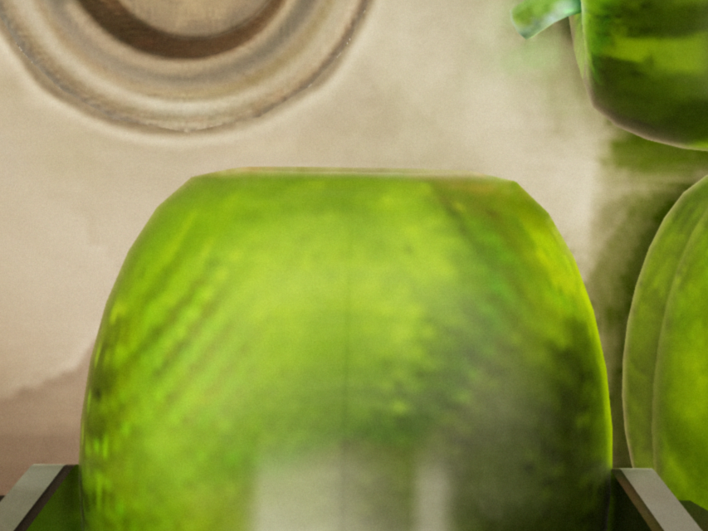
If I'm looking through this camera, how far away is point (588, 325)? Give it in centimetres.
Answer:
approximately 13.3 centimetres
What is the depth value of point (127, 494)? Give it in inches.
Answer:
approximately 4.9 inches
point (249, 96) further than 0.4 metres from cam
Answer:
no
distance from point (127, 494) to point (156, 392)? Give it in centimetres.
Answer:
approximately 1.5 centimetres
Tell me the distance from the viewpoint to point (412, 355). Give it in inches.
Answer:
approximately 4.6 inches
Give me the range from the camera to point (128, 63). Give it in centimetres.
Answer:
approximately 26.1 centimetres
